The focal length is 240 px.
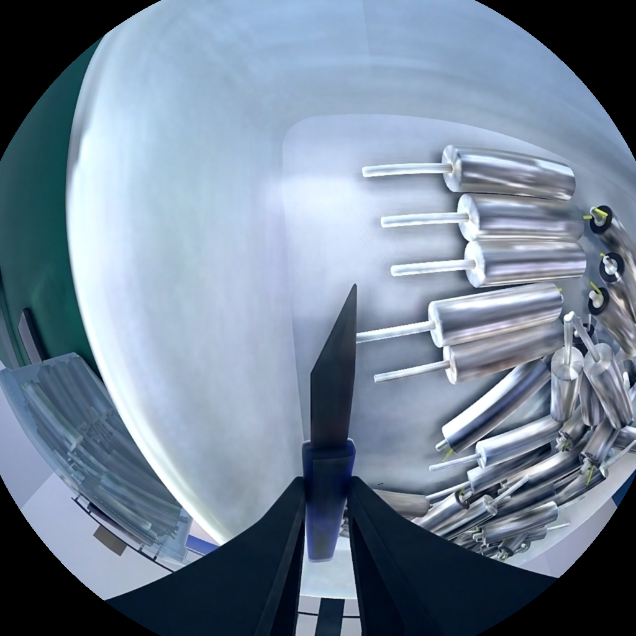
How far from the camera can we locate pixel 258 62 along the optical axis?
3.6cm

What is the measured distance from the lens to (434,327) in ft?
0.226

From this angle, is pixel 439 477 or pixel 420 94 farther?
pixel 439 477

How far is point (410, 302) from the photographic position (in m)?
0.077

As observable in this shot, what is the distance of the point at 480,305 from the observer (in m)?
0.061

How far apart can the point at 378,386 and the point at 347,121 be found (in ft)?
0.309

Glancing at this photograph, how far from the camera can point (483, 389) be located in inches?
3.30

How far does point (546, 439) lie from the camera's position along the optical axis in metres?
0.072

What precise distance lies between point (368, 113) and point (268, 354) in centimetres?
8.7

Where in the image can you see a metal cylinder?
(459,433)

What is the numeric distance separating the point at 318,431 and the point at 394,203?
0.233 feet

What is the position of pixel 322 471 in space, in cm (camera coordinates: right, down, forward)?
(0.1, 4.6, 6.3)

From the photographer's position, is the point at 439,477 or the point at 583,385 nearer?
the point at 583,385

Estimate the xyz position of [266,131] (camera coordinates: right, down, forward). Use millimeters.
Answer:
(-17, -59, 61)

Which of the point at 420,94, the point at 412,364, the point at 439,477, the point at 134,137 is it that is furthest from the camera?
the point at 439,477

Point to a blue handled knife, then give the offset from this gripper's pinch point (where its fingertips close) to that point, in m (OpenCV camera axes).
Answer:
(328, 497), offset (0.000, 0.002, -0.003)

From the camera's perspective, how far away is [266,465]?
0.079 metres

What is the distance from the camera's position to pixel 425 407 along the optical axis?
9.0 centimetres

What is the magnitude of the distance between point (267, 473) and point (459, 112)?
146mm
